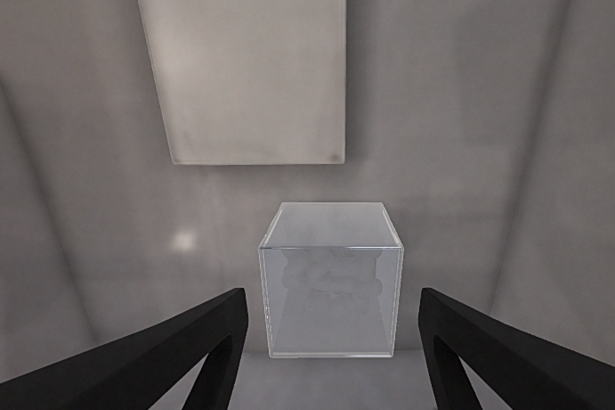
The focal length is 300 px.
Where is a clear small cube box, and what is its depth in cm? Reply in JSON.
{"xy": [311, 292], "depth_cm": 9.2}
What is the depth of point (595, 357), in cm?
8.8
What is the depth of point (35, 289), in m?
0.12
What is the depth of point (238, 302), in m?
0.09
